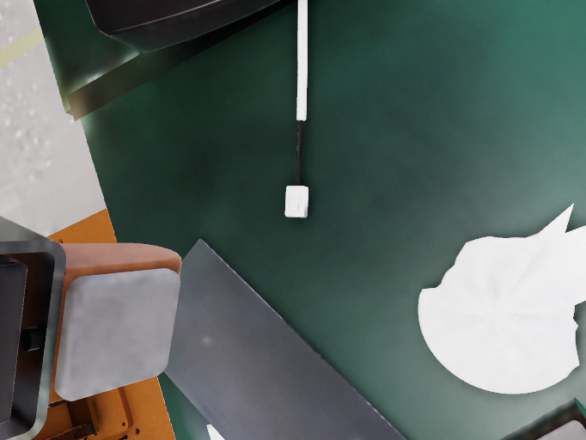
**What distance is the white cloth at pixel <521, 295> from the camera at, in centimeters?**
28.0 cm

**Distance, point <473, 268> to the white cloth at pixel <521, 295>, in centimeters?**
2.7 cm

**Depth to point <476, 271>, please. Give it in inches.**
11.4 in

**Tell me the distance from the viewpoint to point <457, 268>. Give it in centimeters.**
29.4 cm

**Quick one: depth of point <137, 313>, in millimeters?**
101 mm

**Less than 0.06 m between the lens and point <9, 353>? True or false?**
false

